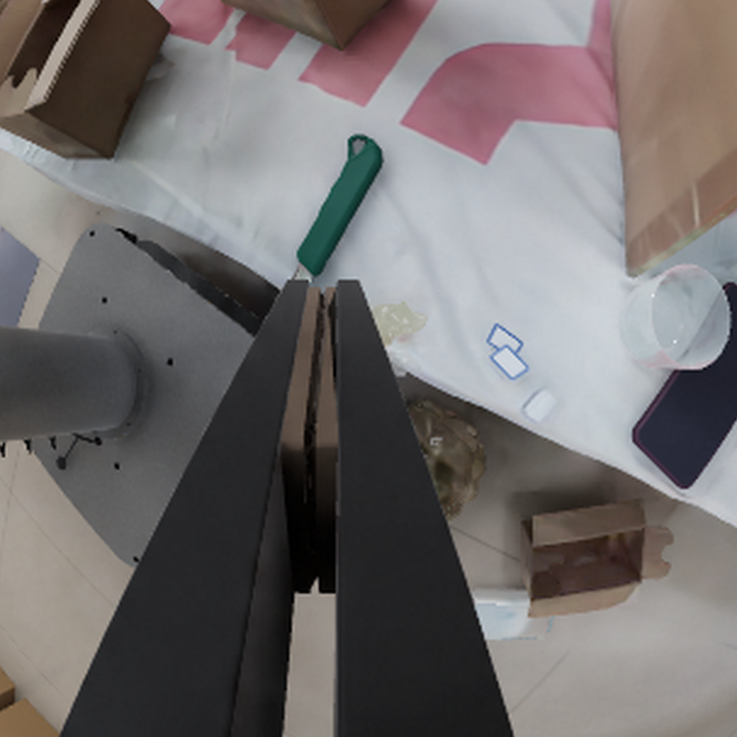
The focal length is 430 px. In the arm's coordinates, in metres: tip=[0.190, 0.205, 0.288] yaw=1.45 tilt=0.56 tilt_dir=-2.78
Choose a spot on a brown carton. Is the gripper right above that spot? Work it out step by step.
Brown carton: pixel (62, 59)
Where the gripper would land: (426, 361)
Error right in the image ≈ -0.298 m
Error up in the image ≈ 0.273 m
Image right, in the arm's axes = (cos(yaw), sin(yaw)) = (cos(1.45), sin(1.45)) = (0.121, 0.993)
Image up, in the arm's axes = (-sin(yaw), cos(yaw)) = (-0.993, 0.121)
Move = error right × image right + error up × image up = -0.298 × (0.121, 0.993) + 0.273 × (-0.993, 0.121) = (-0.307, -0.263) m
New position = tip + move = (0.190, 0.205) + (-0.307, -0.263) = (-0.117, -0.058) m
Length of the move = √((-0.307)² + (-0.263)²) = 0.404 m
Lined up (within 0.02 m)? 0.404 ≥ 0.02, so no
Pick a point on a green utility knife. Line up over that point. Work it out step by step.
Green utility knife: pixel (334, 215)
Where the gripper would land: (426, 361)
Error right in the image ≈ -0.071 m
Error up in the image ≈ 0.119 m
Image right, in the arm's axes = (cos(yaw), sin(yaw)) = (cos(1.45), sin(1.45)) = (0.121, 0.993)
Image up, in the arm's axes = (-sin(yaw), cos(yaw)) = (-0.993, 0.121)
Move = error right × image right + error up × image up = -0.071 × (0.121, 0.993) + 0.119 × (-0.993, 0.121) = (-0.127, -0.056) m
New position = tip + move = (0.190, 0.205) + (-0.127, -0.056) = (0.063, 0.149) m
Length of the move = √((-0.127)² + (-0.056)²) = 0.139 m
Lined up before the move (within 0.02 m)? 0.139 ≥ 0.02, so no
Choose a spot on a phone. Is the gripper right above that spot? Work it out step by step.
Phone: pixel (696, 434)
Where the gripper would land: (426, 361)
Error right in the image ≈ 0.230 m
Error up in the image ≈ -0.066 m
Image right, in the arm's axes = (cos(yaw), sin(yaw)) = (cos(1.45), sin(1.45)) = (0.121, 0.993)
Image up, in the arm's axes = (-sin(yaw), cos(yaw)) = (-0.993, 0.121)
Move = error right × image right + error up × image up = 0.230 × (0.121, 0.993) + (-0.066) × (-0.993, 0.121) = (0.093, 0.220) m
New position = tip + move = (0.190, 0.205) + (0.093, 0.220) = (0.283, 0.425) m
Length of the move = √(0.093² + 0.220²) = 0.239 m
Lined up (within 0.02 m)? 0.239 ≥ 0.02, so no
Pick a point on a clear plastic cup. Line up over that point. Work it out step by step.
Clear plastic cup: pixel (677, 334)
Where the gripper would land: (426, 361)
Error right in the image ≈ 0.211 m
Error up in the image ≈ 0.015 m
Image right, in the arm's axes = (cos(yaw), sin(yaw)) = (cos(1.45), sin(1.45)) = (0.121, 0.993)
Image up, in the arm's axes = (-sin(yaw), cos(yaw)) = (-0.993, 0.121)
Move = error right × image right + error up × image up = 0.211 × (0.121, 0.993) + 0.015 × (-0.993, 0.121) = (0.011, 0.211) m
New position = tip + move = (0.190, 0.205) + (0.011, 0.211) = (0.201, 0.416) m
Length of the move = √(0.011² + 0.211²) = 0.211 m
Lined up before the move (within 0.02 m)? 0.211 ≥ 0.02, so no
